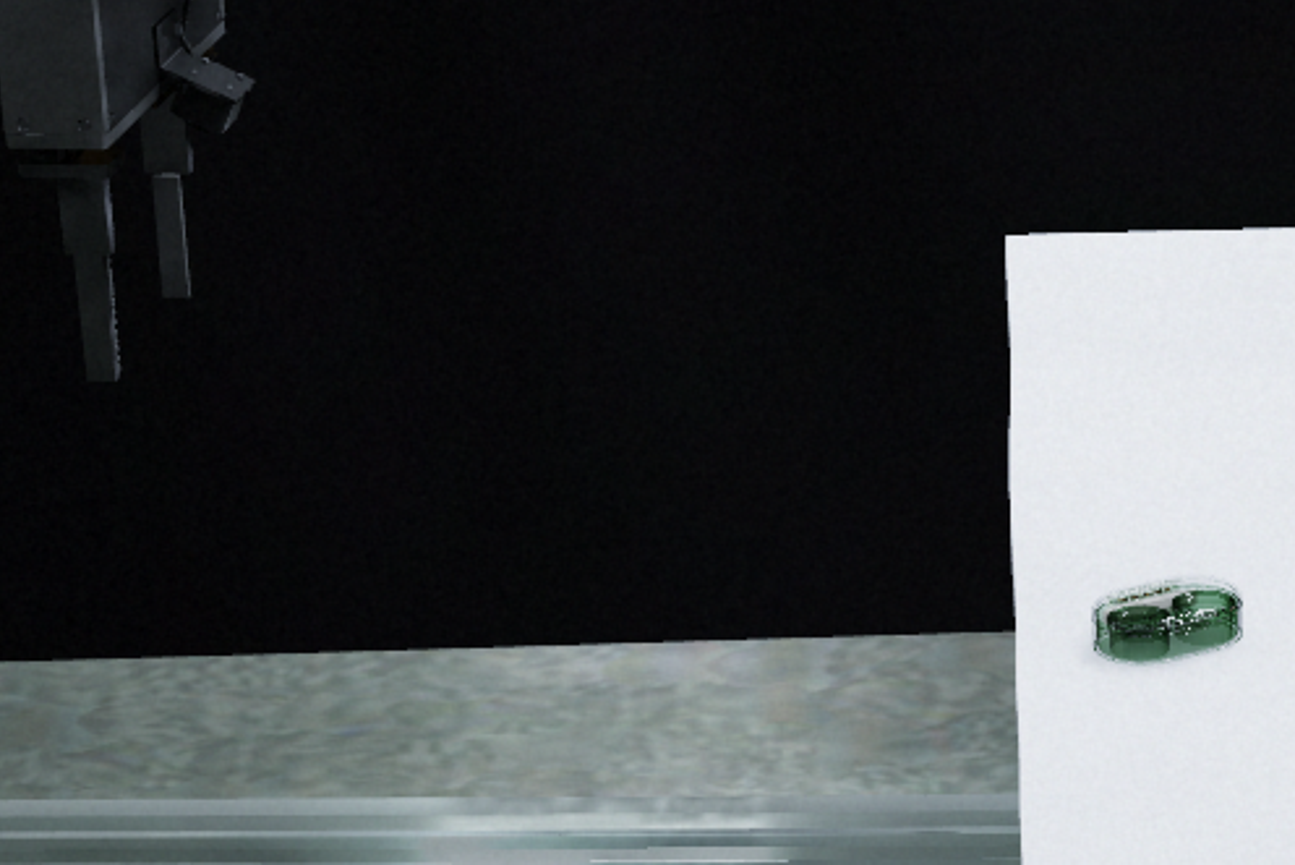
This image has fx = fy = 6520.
Q1. Need the oval plastic case's length. [meters]
A1. 0.06 metres.

